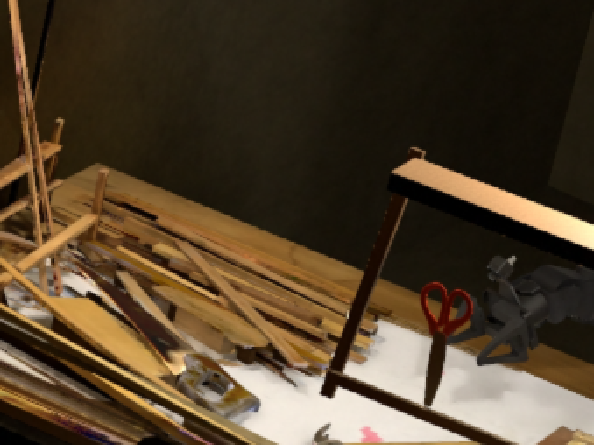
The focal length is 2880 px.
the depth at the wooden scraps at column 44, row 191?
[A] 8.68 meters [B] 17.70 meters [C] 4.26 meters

C

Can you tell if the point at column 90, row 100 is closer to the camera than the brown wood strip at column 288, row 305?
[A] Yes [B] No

B

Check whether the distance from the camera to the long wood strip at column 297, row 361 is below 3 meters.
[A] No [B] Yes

A

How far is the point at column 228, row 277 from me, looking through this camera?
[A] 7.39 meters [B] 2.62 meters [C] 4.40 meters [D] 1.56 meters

C

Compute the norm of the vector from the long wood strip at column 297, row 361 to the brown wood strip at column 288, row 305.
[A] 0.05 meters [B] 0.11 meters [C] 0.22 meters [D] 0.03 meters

C

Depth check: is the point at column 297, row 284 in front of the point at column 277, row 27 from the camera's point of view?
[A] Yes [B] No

A

